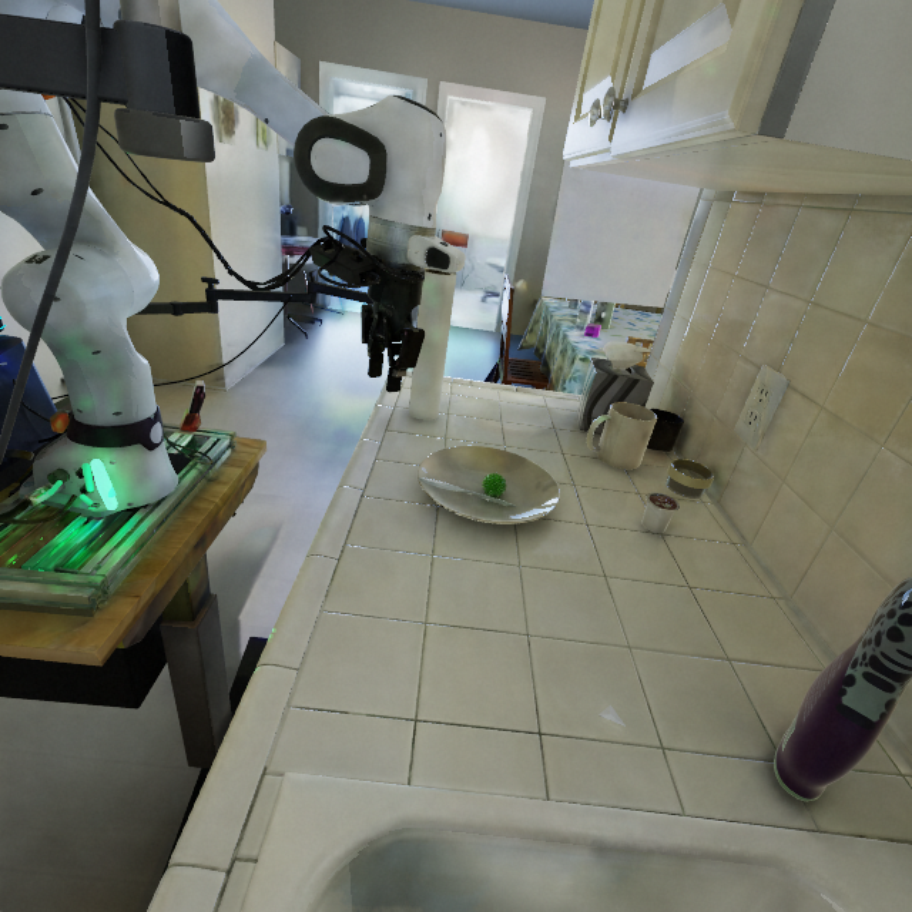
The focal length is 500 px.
- how wide the white mug at x=620, y=421 is? Give it in inches.
- Measured across, the white mug at x=620, y=421 comes to 4 inches.
- Of the two, the cabinet door at x=736, y=60 and the white mug at x=620, y=421, which one is farther back?
- As for the cabinet door at x=736, y=60 and the white mug at x=620, y=421, the farther away is the white mug.
- The purple bottle at x=867, y=700 and the short round container at x=686, y=480: which one is nearer to the camera?
- Comparing the purple bottle at x=867, y=700 and the short round container at x=686, y=480, the smaller distance from the camera belongs to the purple bottle.
